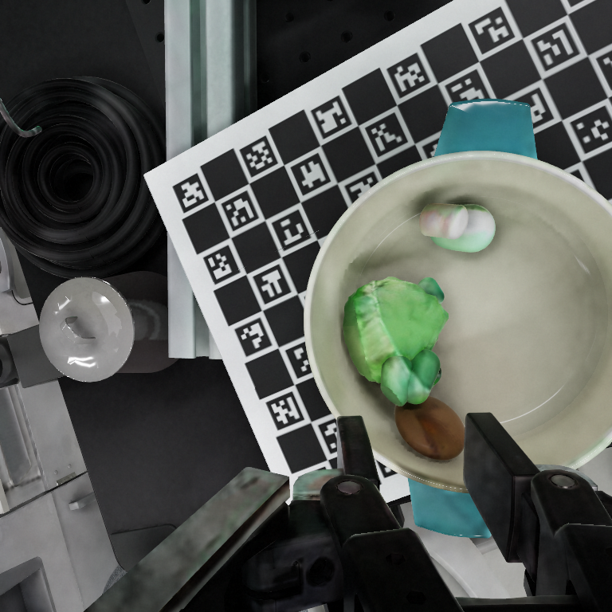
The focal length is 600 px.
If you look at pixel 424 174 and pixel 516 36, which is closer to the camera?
pixel 424 174

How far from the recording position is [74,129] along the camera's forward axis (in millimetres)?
356

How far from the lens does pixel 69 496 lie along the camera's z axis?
92.3 cm

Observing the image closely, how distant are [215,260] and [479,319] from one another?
13.2cm

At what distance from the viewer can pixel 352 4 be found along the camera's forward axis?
1.081ft

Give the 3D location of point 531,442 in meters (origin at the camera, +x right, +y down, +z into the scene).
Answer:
(0.095, 0.058, 0.253)

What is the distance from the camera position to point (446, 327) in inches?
10.89

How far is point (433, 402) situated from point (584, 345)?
0.070m

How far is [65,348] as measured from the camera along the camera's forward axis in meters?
0.315

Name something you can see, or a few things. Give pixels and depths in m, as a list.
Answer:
- small pot lid (102, 325): 0.309 m
- pale green toy (456, 224): 0.243 m

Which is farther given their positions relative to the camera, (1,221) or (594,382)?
(1,221)

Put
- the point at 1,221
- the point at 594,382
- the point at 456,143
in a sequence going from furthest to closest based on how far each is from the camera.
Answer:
the point at 1,221 → the point at 594,382 → the point at 456,143

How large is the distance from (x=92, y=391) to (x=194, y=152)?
0.590ft

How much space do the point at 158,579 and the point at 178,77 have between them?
0.279 meters

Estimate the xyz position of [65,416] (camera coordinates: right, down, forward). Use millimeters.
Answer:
(-388, 178, 970)

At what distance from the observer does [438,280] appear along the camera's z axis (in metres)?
0.276

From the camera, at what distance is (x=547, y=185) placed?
0.746 ft

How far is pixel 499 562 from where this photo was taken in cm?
109.0
